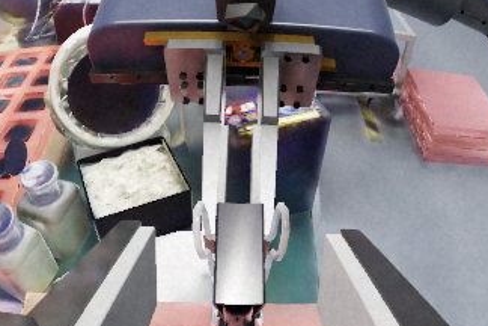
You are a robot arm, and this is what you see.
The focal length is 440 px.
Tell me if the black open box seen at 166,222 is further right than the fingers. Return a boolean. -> false
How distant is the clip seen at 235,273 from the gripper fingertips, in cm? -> approx. 3.7 cm
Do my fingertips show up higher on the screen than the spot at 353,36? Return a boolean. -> false
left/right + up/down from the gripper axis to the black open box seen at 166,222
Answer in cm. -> left: 7.4 cm, then down: 9.7 cm
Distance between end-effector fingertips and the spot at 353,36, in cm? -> approx. 14.7 cm
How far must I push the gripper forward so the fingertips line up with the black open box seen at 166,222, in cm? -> approx. 33.6 cm
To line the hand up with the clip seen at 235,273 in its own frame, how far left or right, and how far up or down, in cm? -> left: 0.1 cm, then down: 1.6 cm
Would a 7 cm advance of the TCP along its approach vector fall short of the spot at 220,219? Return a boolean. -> false
